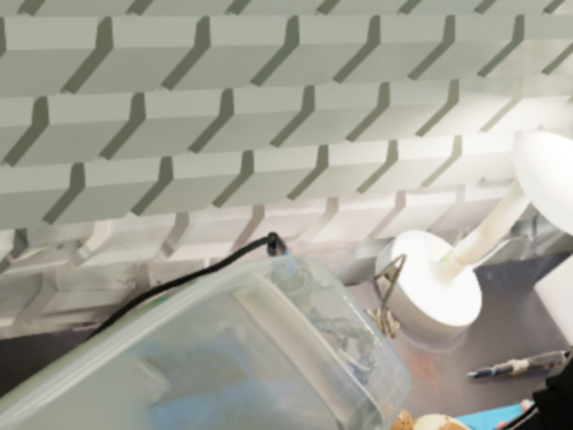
Q: Taking the point at column 102, row 204 as the closer one, how much farther is the white desk lamp near column 424, row 300 (meters)? Answer in JSON.
A: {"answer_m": 0.28}
Q: Distance, the point at column 283, row 102 to the white desk lamp near column 424, row 300 (meters)? Answer in JSON.
A: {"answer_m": 0.35}
Q: Is the point at column 143, row 87 more remote from the camera than the point at column 522, row 132? Answer in JSON.
A: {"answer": false}
Q: If I'm looking through this camera, how far away is the point at column 348, row 158 (meters)? Answer in JSON.
A: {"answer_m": 1.56}
Q: What distance is the point at column 283, row 102 from the camera at (meters)? Answer in JSON.
A: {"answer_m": 1.42}
Q: how far away is the point at column 143, row 87 from the point at column 440, row 102
Report lengths in meters. Answer in JSON.
A: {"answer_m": 0.33}
Q: Quick one: the point at column 440, row 102 nearer the lens than the point at column 134, row 104? Answer in JSON.
A: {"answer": false}
